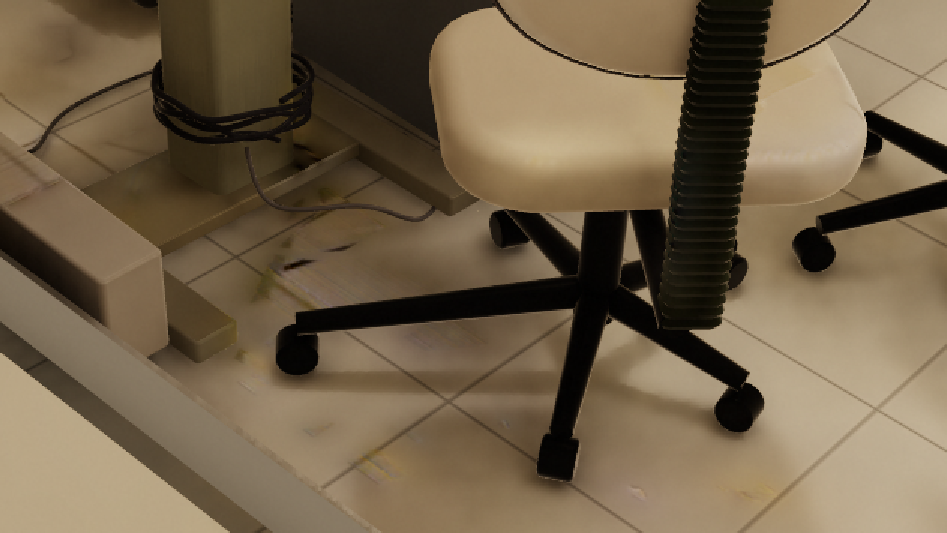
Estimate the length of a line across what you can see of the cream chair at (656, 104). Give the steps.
True span: about 42.8 cm
Edges: (452, 21), (848, 183)
Span in the image = sqrt((848 - 452)^2 + (183 - 21)^2) = 428 px
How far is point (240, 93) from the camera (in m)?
2.034
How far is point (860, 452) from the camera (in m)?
1.922
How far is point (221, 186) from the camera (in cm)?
209.0
